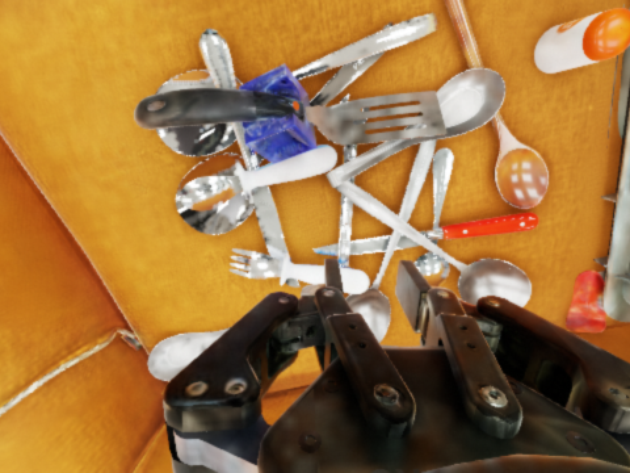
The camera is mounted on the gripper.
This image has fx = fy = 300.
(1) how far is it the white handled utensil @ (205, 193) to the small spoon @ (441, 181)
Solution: 20.6 cm.
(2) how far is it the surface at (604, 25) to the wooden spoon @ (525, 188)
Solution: 12.5 cm.
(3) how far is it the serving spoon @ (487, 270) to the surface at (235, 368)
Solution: 30.2 cm.
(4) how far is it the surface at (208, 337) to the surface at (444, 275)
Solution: 26.5 cm.
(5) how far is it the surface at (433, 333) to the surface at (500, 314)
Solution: 2.7 cm.
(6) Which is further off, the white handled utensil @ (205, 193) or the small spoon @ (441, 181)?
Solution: The small spoon.
